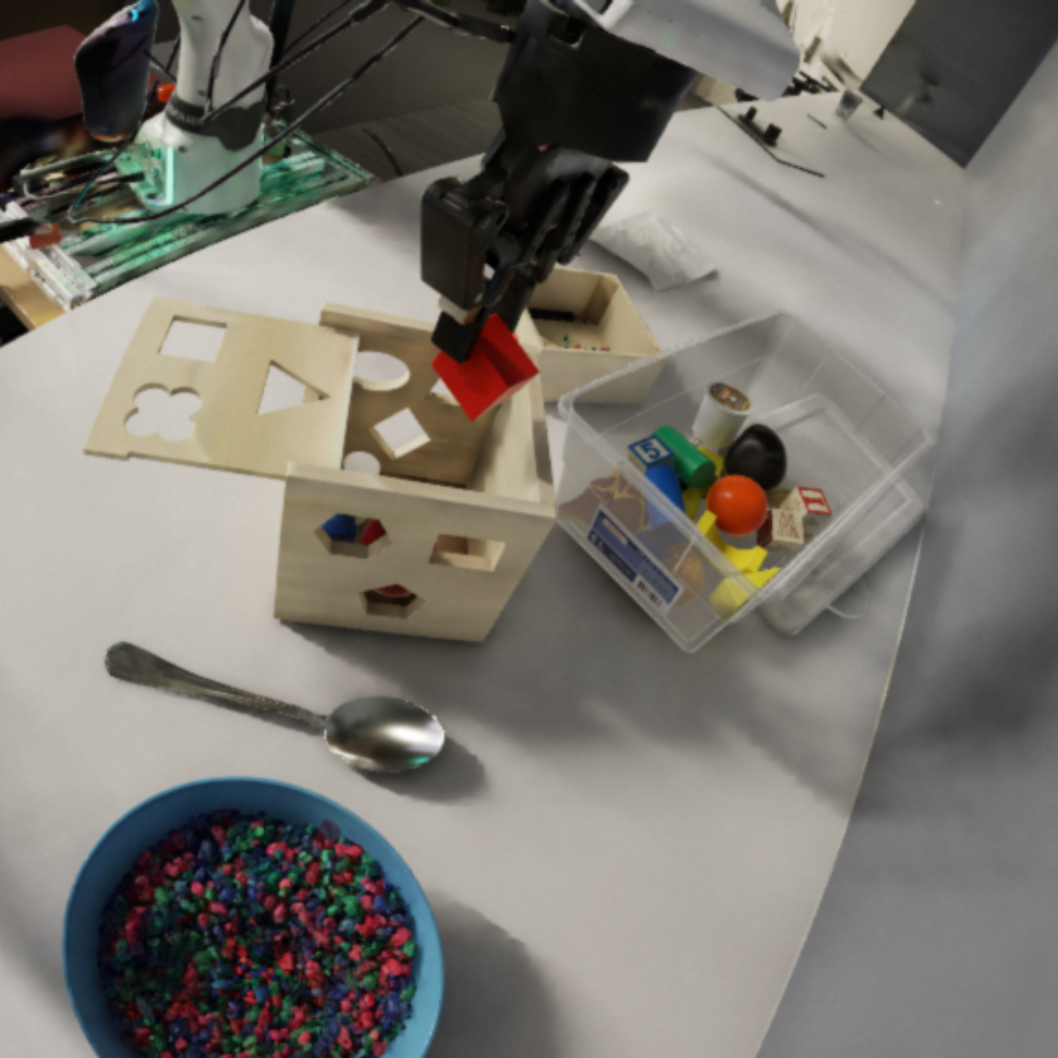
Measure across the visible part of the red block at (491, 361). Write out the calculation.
Real size ≈ 4.4 cm
Opposite edges: (450, 392), (518, 342)
Size in pixels = √((518 − 450)² + (392 − 342)²) = 84 px
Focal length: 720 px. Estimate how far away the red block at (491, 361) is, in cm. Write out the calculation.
Depth = focal length × real size / size in pixels = 720 × 4.4 / 84 = 37.7 cm
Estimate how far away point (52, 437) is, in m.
0.43
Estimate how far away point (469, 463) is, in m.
0.53
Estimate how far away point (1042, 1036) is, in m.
0.20
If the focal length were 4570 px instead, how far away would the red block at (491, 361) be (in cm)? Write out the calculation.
Depth = focal length × real size / size in pixels = 4570 × 4.4 / 84 = 239.4 cm
